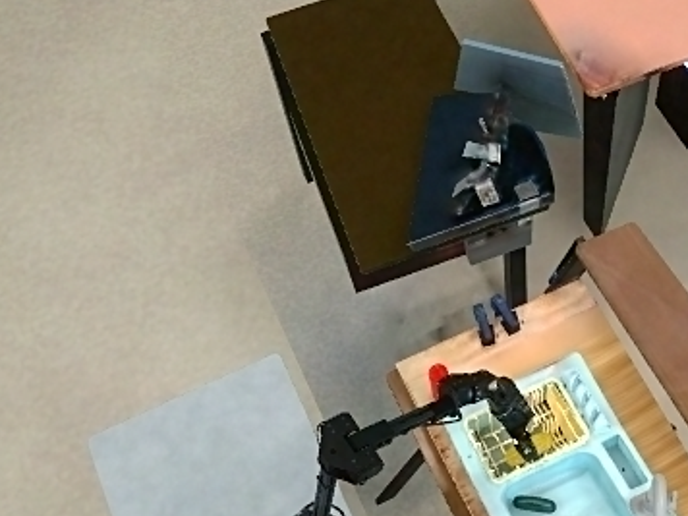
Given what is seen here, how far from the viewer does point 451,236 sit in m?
2.474

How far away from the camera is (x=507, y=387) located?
1991 mm

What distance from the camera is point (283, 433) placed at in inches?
88.94

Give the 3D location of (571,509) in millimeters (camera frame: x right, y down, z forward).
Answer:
(378, 418, 2070)

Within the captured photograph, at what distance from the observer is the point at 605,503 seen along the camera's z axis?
6.774ft

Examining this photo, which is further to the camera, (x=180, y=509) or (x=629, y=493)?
(x=180, y=509)

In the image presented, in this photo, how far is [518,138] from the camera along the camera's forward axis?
252.8 centimetres

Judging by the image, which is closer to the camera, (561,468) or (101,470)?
(561,468)

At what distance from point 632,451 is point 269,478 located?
0.636m

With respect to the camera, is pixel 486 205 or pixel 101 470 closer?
pixel 101 470

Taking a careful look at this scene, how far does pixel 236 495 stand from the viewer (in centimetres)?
221.6

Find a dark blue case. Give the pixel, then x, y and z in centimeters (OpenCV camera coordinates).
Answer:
[455,217], at (21.9, -8.0, 245.9)

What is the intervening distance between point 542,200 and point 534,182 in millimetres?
39

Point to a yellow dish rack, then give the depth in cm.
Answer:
(569, 426), 207.7 cm

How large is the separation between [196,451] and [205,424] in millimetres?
52

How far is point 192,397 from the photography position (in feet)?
7.607

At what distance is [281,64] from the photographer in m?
2.883

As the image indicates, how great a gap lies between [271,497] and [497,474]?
15.73 inches

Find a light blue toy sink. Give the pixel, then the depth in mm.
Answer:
[600,495], 2073 mm

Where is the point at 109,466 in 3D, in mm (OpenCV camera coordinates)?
(-418, 372, 2276)
